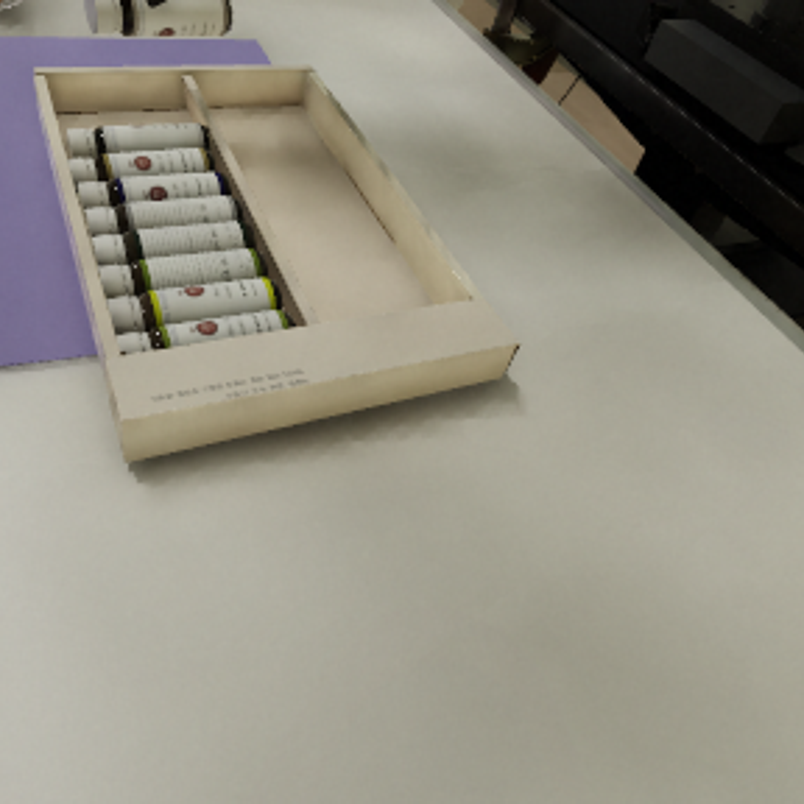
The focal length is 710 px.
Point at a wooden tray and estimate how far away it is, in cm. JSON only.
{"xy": [300, 149], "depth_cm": 46.7}
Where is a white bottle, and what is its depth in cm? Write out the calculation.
Position in the image: (127, 168)
Opposite edges: (95, 168), (213, 159)
Size in the image = sqrt((213 - 95)^2 + (168 - 159)^2) = 118 px
Physical size: about 6.3 cm
Distance from the camera = focal length * physical size / size in the image = 710 * 6.3 / 118 = 37.9 cm
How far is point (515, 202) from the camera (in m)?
0.476
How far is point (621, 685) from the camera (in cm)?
26.1
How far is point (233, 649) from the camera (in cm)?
24.6
